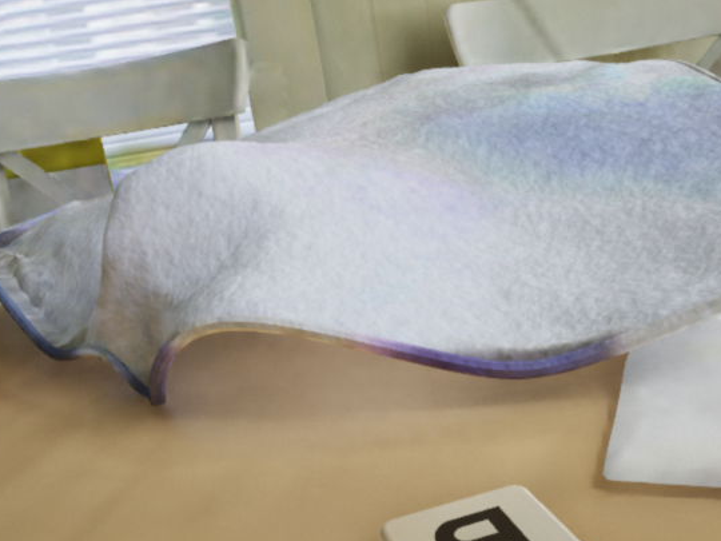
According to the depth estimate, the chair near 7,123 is 0.98 meters from the camera.
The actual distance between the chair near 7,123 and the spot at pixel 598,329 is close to 1.02 meters.
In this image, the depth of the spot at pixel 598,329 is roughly 0.12 meters.
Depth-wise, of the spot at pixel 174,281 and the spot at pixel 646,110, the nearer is the spot at pixel 174,281.
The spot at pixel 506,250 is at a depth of 0.15 meters.
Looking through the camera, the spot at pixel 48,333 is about 0.19 meters away.
